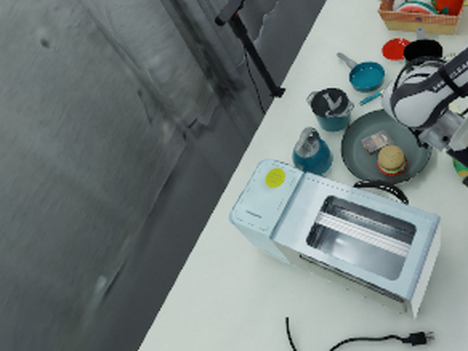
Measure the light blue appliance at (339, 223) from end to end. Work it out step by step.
Physical size ≈ 45.4 cm
Edge pixels: (247, 182), (434, 265)
Size in pixels = √((434 − 247)² + (265 − 182)²) = 205 px
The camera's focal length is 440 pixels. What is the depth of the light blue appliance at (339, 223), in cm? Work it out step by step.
Distance from the camera = focal length × physical size / size in pixels = 440 × 45.4 / 205 = 97.4 cm
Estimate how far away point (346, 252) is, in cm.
100.1
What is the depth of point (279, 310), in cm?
108.0
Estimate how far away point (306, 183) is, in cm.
102.5
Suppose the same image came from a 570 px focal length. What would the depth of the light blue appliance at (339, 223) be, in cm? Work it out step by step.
Distance from the camera = focal length × physical size / size in pixels = 570 × 45.4 / 205 = 126.2 cm
